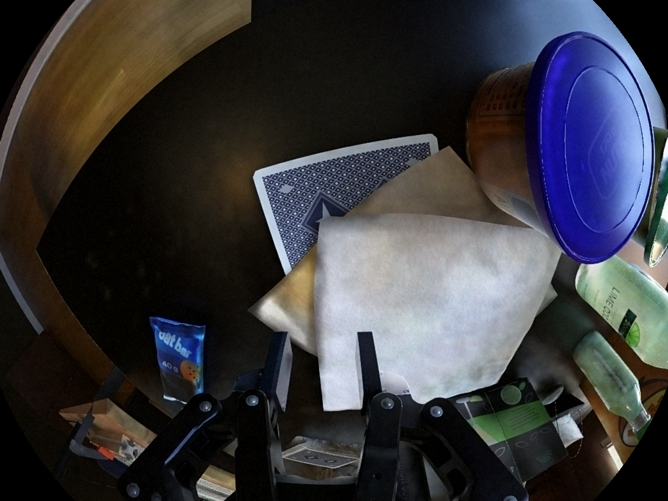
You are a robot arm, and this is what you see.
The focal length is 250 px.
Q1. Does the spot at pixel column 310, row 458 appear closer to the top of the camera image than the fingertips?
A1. No.

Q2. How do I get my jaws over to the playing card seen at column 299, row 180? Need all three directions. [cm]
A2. The displacement from the fingertips to the playing card seen at column 299, row 180 in the end-effector frame is 1.0 centimeters left, 8.0 centimeters up and 2.1 centimeters forward.

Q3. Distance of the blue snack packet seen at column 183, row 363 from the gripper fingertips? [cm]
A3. Right now, the blue snack packet seen at column 183, row 363 is 11.6 centimeters from the gripper tips.

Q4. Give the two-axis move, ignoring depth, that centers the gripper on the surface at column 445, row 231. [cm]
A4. The sideways and vertical offset from the gripper's axis to the surface at column 445, row 231 is 6.1 centimeters right and 5.7 centimeters up.

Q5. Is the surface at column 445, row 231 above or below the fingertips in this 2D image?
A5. In the 2D image, the surface at column 445, row 231 is above the fingertips.

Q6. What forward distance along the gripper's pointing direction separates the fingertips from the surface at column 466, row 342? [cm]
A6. Ignoring sideways offset, the surface at column 466, row 342 is ahead of the fingertips along the tool axis by 1.7 centimeters.

